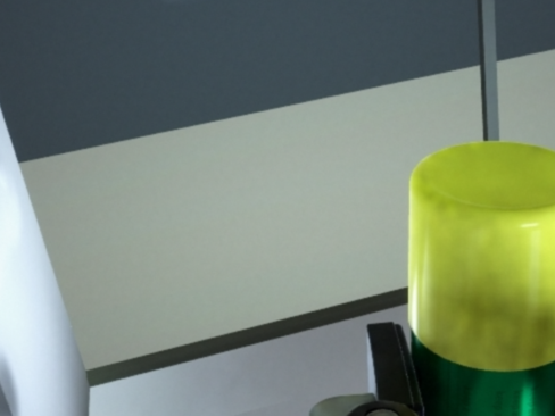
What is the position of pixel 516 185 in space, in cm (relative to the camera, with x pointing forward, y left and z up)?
(12.7, -3.9, 0.4)

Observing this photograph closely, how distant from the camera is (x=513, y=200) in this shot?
12.2cm

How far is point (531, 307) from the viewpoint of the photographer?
12.5 centimetres

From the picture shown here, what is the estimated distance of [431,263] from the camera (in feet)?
0.42

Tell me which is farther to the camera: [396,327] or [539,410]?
[396,327]

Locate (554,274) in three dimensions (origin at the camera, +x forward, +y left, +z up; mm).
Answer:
(123, -44, -10)

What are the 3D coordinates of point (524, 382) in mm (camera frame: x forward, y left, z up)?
(133, -42, -30)

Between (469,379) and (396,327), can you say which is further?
(396,327)

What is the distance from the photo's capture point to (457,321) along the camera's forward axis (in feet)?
0.43

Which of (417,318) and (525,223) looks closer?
(525,223)

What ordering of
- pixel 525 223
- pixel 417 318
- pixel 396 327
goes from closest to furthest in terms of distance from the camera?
pixel 525 223, pixel 417 318, pixel 396 327

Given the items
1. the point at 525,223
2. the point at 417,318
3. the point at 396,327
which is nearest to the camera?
the point at 525,223

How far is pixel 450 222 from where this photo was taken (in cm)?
12.3

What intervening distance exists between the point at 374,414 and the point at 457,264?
0.03 metres

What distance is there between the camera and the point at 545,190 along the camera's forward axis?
0.12m

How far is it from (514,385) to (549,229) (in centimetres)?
3.0

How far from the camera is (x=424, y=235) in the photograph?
0.424ft

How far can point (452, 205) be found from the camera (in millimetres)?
123

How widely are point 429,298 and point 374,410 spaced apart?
22 millimetres

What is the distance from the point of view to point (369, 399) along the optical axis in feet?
0.45

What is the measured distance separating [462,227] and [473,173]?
14 mm

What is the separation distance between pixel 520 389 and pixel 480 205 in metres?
0.04

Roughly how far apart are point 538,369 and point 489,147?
0.130 feet
